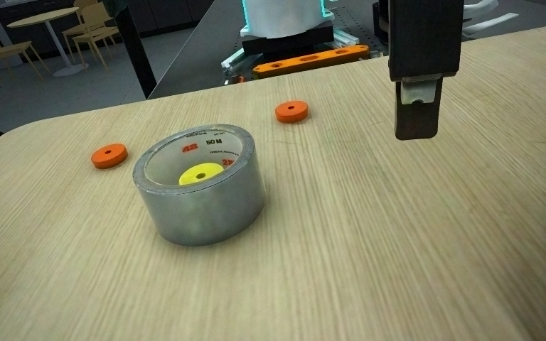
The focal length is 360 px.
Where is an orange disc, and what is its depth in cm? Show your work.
Location: (283, 110)
Edge pixels: (275, 112), (308, 112)
Apparent span = 308 - 275 = 33 px
Physical span: about 3.6 cm
Distance = focal length * physical span / apparent span = 360 * 3.6 / 33 = 39.3 cm
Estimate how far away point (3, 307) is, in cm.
24.4
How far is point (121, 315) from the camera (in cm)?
22.1
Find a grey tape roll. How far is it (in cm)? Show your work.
Location: (203, 209)
Edge pixels: (144, 205), (260, 166)
Apparent span = sqrt((260 - 144)^2 + (205 - 166)^2) = 122 px
Physical span: about 8.5 cm
Distance = focal length * physical span / apparent span = 360 * 8.5 / 122 = 25.1 cm
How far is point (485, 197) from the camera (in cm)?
24.8
